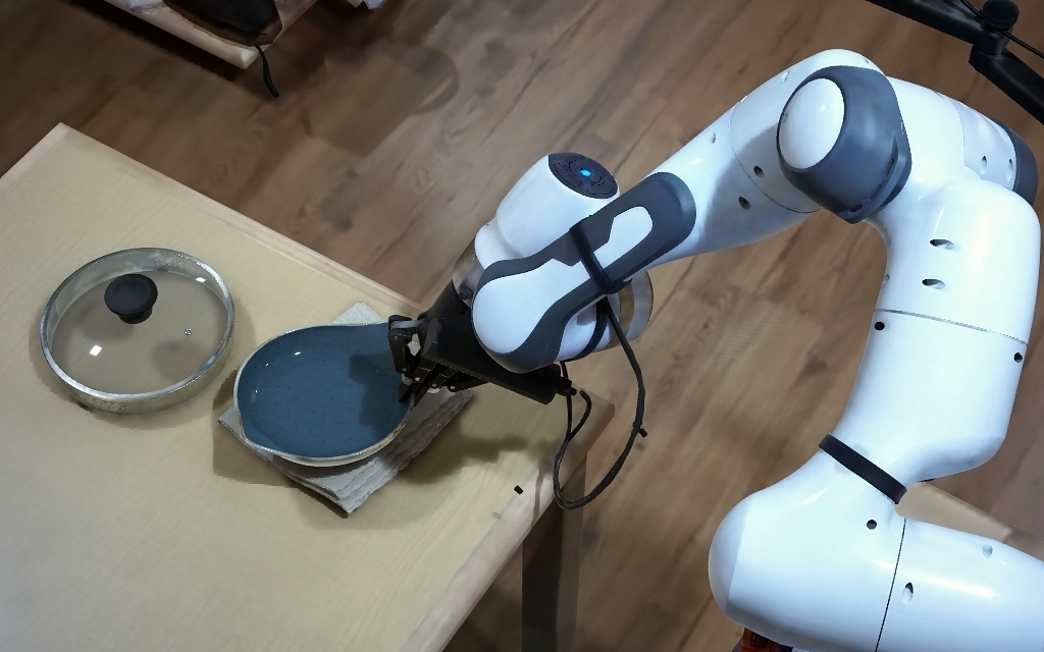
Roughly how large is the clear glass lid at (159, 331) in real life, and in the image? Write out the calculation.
Actual span ~ 20.5 cm
Edges: (40, 331), (234, 331)
Span in the image = 234 - 40 = 194 px
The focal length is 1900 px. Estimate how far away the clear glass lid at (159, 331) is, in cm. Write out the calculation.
Depth = focal length * actual span / span in the image = 1900 * 20.5 / 194 = 200.8 cm
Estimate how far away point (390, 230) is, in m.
3.16
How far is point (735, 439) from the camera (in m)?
2.91
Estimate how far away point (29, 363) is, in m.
2.03
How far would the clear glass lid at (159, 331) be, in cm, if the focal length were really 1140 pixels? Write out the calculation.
Depth = focal length * actual span / span in the image = 1140 * 20.5 / 194 = 120.5 cm
